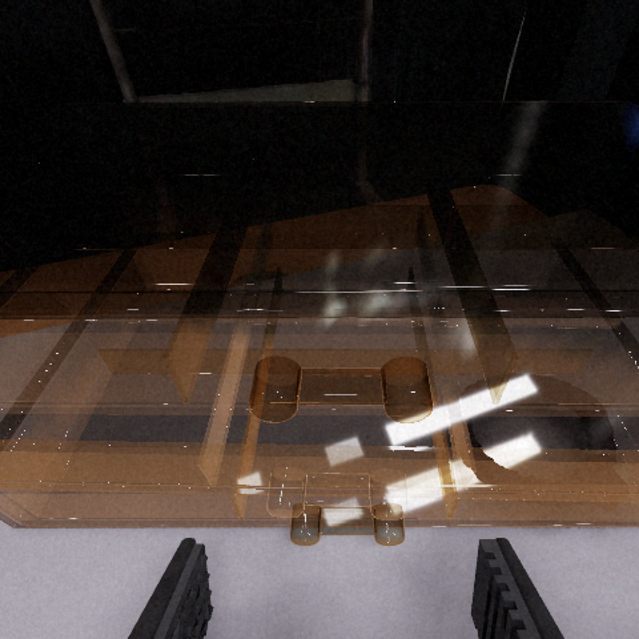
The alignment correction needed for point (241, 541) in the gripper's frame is 0.04 m to the left and 0.02 m down.
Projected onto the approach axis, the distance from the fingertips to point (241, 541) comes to 0.03 m.
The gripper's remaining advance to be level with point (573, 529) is 0.04 m.
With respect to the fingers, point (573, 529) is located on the right.
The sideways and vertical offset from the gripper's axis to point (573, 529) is 0.08 m to the right and 0.02 m down.
